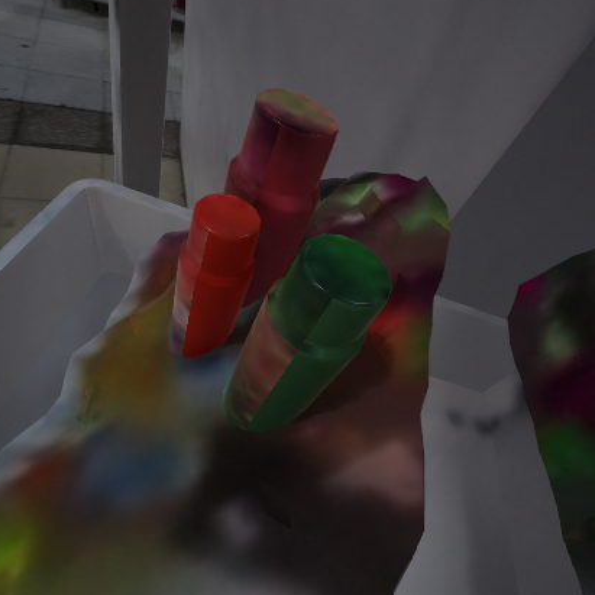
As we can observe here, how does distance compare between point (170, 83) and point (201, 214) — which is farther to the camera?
point (170, 83)

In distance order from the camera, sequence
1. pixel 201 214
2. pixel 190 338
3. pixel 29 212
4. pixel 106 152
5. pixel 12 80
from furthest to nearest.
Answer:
pixel 12 80
pixel 106 152
pixel 29 212
pixel 190 338
pixel 201 214

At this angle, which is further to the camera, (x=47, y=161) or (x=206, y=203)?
(x=47, y=161)

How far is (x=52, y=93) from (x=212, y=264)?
6.511 feet

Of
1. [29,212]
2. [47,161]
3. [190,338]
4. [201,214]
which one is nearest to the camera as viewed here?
[201,214]

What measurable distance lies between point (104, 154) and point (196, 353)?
1.593m

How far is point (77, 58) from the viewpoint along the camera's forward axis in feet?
5.850

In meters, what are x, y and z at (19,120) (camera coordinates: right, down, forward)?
(-1.064, -0.654, 1.374)

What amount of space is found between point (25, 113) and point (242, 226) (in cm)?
184.0

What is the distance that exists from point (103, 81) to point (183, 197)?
0.847 metres

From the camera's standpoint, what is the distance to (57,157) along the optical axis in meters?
1.310

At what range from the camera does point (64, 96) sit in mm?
1558

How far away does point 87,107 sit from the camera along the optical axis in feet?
5.103

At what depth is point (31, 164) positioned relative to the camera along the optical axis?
1249 mm

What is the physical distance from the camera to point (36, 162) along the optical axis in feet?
4.138

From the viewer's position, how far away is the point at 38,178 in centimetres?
121.6

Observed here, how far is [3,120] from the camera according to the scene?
4.419 feet

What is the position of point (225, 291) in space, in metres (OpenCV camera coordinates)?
(-0.016, -0.001, 0.075)

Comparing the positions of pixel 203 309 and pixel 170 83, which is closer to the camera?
pixel 203 309

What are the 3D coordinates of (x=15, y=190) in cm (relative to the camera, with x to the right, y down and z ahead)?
(-92.1, -33.8, 115.4)

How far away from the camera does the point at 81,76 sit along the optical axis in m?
1.698

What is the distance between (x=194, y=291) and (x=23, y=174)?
150.8 cm
